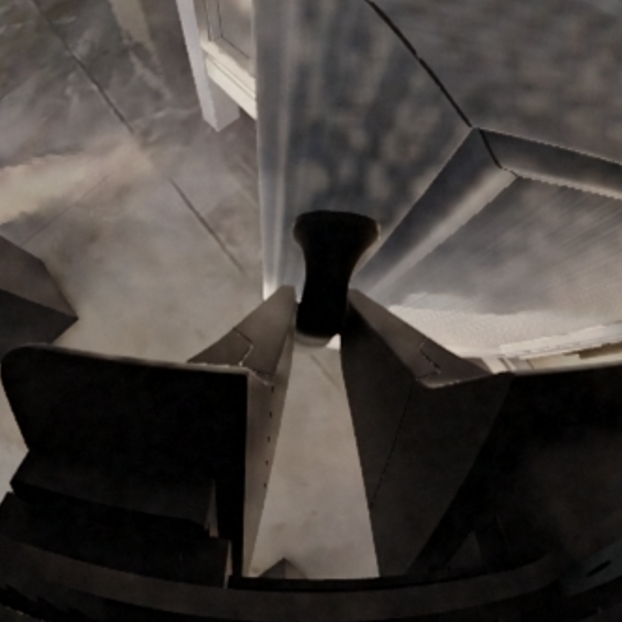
**What distance is the surface at [506, 615] from the camera at? (Unit: cm)**
3.4 centimeters

**In this picture, how far from the camera is the surface at [379, 169]? (Unit: cm)**
6.2 centimeters

**What's the distance to the surface at [549, 225] from the camera position? (Unit: cm)**
9.8 centimeters

